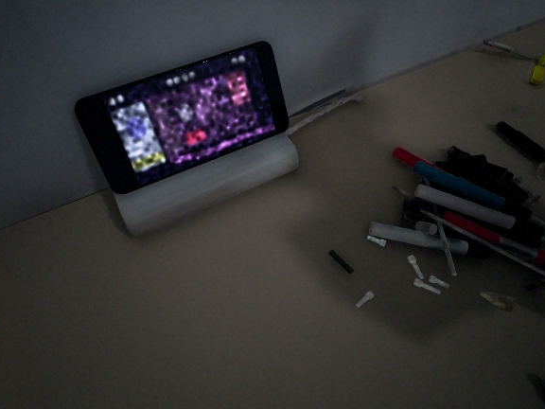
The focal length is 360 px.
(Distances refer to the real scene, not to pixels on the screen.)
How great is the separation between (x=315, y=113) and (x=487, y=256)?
19.3 cm

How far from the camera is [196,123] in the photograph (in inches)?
10.82

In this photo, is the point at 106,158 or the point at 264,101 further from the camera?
the point at 264,101

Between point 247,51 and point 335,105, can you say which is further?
point 335,105

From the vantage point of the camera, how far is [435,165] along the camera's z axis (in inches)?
12.46

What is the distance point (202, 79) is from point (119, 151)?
0.081 meters

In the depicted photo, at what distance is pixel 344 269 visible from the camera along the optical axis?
264 mm

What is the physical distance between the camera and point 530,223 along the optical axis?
0.265m

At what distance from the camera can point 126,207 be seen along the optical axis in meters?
0.264

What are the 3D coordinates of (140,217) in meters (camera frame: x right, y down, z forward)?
(-0.098, 0.009, 0.262)

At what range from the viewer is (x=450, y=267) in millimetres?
246

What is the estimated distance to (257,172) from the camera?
0.292m

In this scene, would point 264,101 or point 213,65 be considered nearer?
point 213,65

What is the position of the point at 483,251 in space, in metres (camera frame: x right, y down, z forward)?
(0.143, 0.032, 0.259)

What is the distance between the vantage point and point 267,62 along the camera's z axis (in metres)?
0.284

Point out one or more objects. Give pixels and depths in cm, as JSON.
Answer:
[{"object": "white pen barrel", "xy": [485, 215], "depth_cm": 26.9}, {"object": "phone stand", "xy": [152, 202], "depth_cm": 26.7}, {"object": "light grey cylinder", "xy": [404, 232], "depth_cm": 26.8}, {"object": "red pen barrel", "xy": [453, 219], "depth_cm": 26.9}]

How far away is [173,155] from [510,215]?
254mm

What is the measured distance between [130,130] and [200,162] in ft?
0.189
